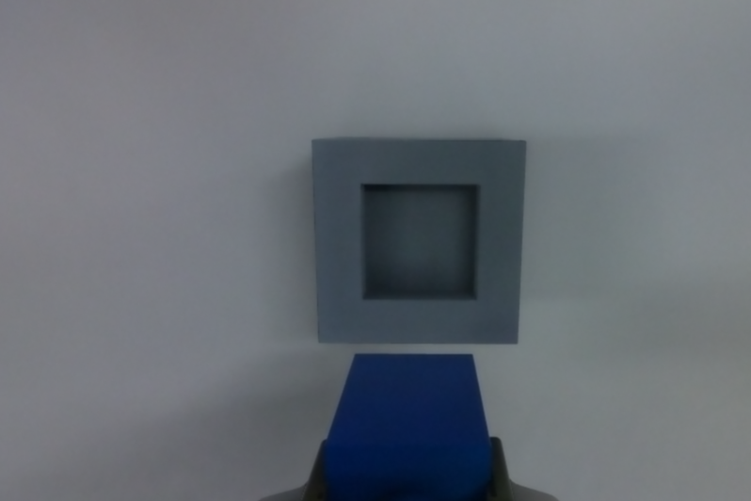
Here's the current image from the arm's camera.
Pointing the fingers straight at the grey hollow block seen at [432, 267] calls for a shift of eight millimetres to the right and forty-one millimetres up.
In camera coordinates, the grey hollow block seen at [432, 267] has a depth of two hundred eighty-eight millimetres.
